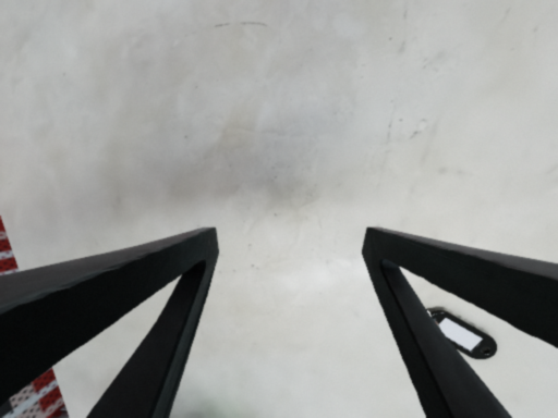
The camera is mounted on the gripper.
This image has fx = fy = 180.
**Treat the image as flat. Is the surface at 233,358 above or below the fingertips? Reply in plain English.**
The surface at 233,358 appears below the fingertips in the image.

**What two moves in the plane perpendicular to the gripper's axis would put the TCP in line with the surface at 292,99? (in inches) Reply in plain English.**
Shift it 0.2 inches to the right and 2.6 inches up.

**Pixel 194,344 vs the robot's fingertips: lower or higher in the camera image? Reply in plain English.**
In the camera image, pixel 194,344 appears lower than the robot's fingertips.

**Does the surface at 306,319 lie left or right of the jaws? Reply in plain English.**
right

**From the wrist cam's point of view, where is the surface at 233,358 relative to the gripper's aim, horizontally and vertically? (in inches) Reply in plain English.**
Needs 2.0 inches to the left and 6.8 inches down to point at the surface at 233,358.

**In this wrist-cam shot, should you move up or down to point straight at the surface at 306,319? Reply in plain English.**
Looks like down.

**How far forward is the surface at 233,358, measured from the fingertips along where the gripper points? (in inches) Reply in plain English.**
Close to 1.4 inches.

